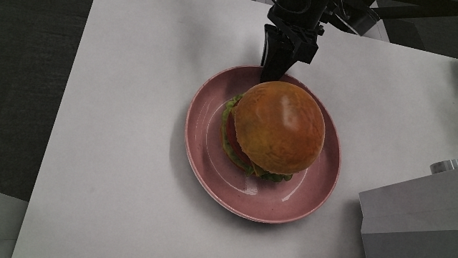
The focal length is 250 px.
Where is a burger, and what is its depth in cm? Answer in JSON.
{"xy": [279, 115], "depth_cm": 24.5}
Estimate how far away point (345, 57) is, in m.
0.467
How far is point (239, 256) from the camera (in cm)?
28.1
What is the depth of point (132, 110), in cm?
31.6
